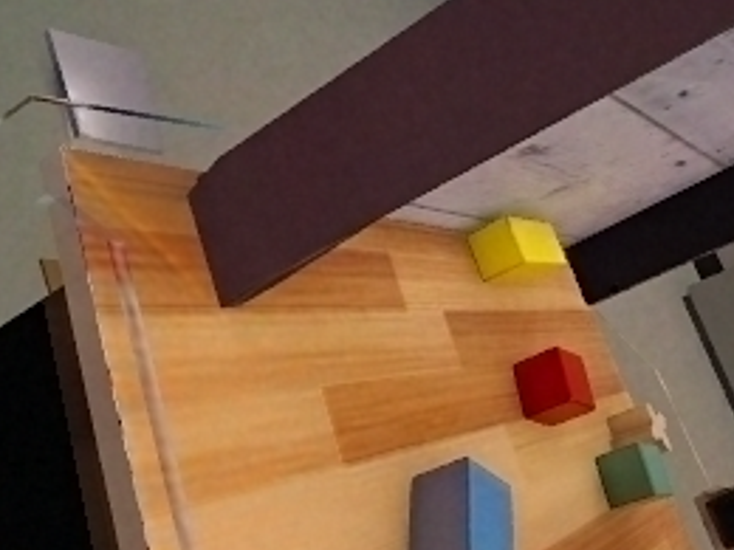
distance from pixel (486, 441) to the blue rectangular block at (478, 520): 9 centimetres
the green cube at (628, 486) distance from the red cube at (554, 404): 8 centimetres
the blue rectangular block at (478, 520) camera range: 30 centimetres
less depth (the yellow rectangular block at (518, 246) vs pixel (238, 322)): Pixel (238, 322)
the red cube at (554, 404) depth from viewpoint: 40 centimetres
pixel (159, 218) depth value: 28 centimetres
